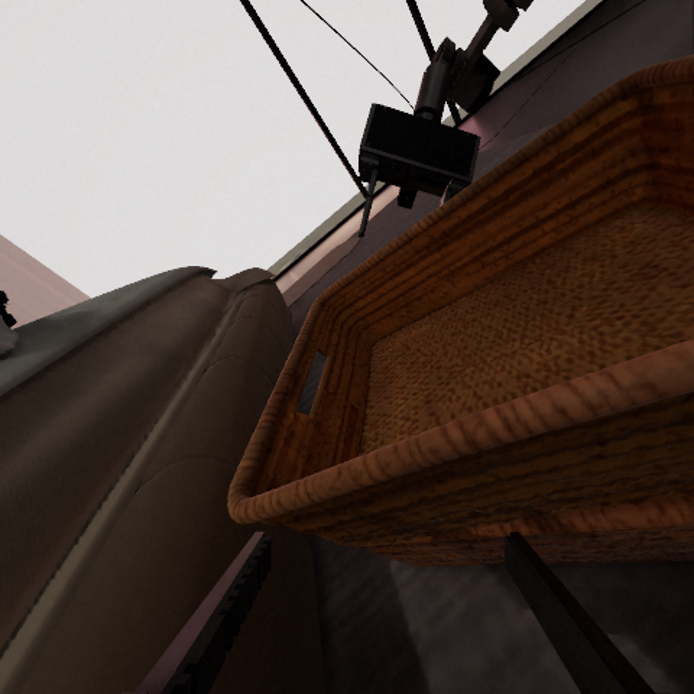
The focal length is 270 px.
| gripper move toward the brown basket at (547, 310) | 165 millimeters right / 121 millimeters up / 164 millimeters forward. |
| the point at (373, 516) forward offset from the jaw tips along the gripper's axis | 60 millimeters. |
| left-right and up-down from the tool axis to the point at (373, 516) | 6 millimeters left / 22 millimeters down. |
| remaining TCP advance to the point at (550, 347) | 133 millimeters. |
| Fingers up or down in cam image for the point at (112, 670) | Down. |
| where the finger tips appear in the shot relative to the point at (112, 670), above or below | Above. |
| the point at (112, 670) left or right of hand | Left. |
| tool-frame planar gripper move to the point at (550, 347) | 149 millimeters right / 83 millimeters up. |
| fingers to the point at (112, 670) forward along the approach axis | 27 millimeters. |
